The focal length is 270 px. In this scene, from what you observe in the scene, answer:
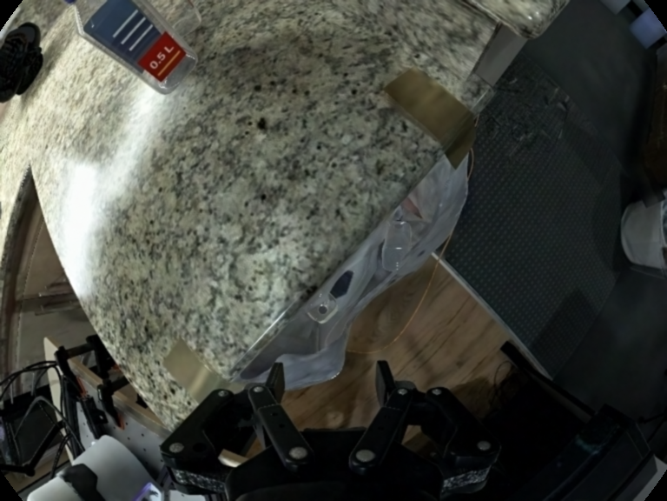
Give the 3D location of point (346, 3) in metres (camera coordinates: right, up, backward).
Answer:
(0.013, 0.254, -0.203)

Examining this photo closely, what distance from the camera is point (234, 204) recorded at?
222mm

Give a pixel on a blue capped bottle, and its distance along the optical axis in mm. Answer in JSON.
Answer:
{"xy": [156, 42], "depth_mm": 164}

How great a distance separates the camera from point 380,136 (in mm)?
210

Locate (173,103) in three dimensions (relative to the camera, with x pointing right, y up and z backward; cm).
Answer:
(-17.3, 15.8, -23.2)

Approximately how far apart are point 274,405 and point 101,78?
48.7 cm

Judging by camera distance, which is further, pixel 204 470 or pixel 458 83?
pixel 458 83

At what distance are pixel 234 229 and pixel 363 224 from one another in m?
0.107

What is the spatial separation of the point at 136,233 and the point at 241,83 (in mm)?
185

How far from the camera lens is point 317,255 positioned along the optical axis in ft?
0.703

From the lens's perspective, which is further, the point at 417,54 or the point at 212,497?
the point at 212,497

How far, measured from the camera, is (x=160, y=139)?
233 millimetres

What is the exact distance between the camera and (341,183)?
0.698ft

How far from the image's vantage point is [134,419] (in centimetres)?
31.5

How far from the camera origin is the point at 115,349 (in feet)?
0.784

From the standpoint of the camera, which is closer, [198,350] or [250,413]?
[250,413]

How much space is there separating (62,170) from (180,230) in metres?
0.282

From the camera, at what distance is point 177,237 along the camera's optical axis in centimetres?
22.8
